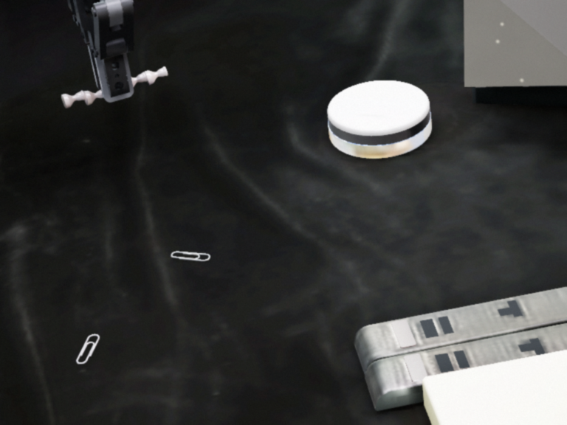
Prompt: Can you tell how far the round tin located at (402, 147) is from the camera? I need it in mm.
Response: 941

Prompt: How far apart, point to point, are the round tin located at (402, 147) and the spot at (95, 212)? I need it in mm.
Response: 220

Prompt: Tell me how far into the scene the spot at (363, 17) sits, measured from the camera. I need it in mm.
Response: 1132

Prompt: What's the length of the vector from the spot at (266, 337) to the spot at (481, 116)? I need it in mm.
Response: 278

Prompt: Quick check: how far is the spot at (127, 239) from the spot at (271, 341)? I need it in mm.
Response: 155

